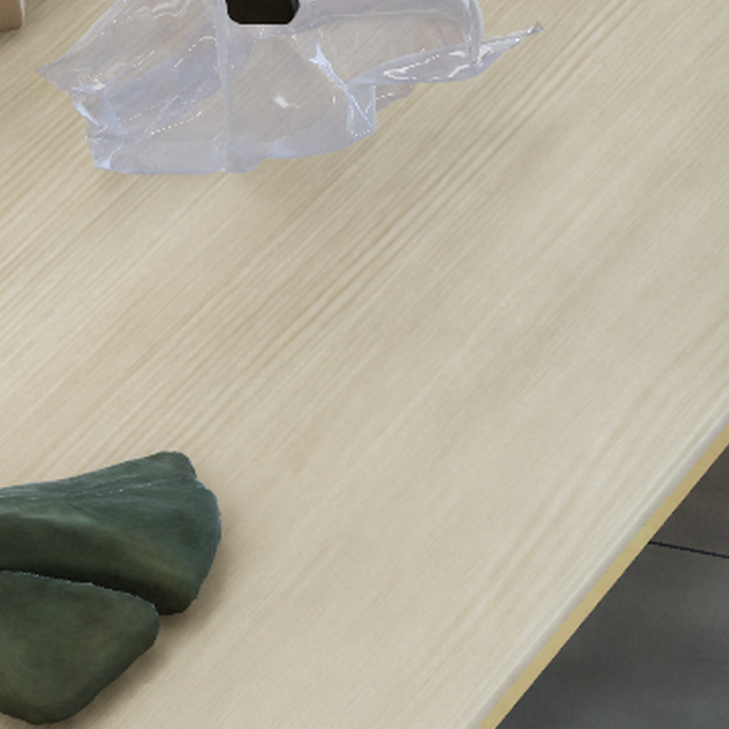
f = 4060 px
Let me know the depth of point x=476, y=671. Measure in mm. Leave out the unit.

1088

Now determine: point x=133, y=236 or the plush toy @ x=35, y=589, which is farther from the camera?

point x=133, y=236

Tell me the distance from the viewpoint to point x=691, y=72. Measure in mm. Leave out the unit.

1352

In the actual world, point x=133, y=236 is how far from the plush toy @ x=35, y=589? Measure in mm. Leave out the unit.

229

